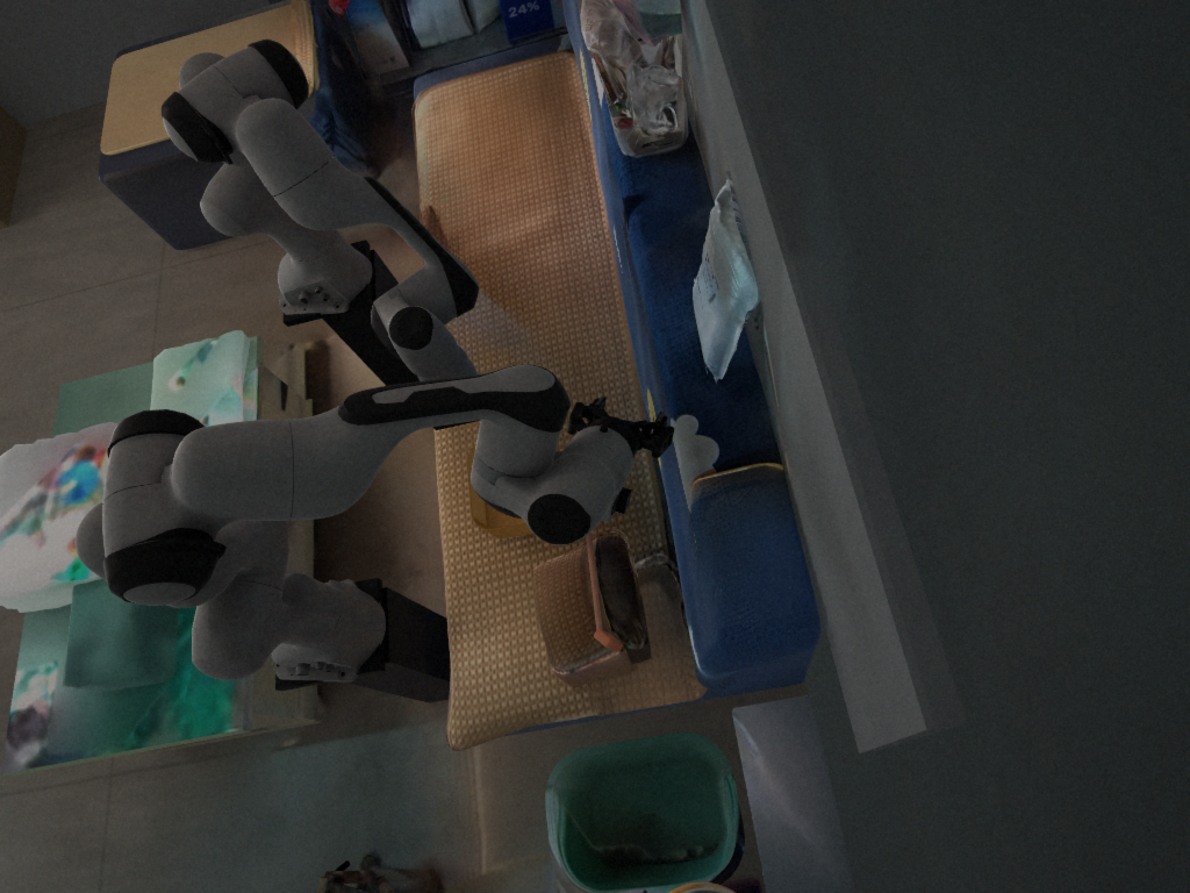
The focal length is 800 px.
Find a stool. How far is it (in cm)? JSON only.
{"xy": [335, 877], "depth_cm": 165.3}
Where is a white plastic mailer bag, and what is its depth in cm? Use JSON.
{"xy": [729, 281], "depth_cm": 110.3}
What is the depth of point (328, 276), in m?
1.691
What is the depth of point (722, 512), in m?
1.172
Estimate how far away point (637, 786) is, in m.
1.774
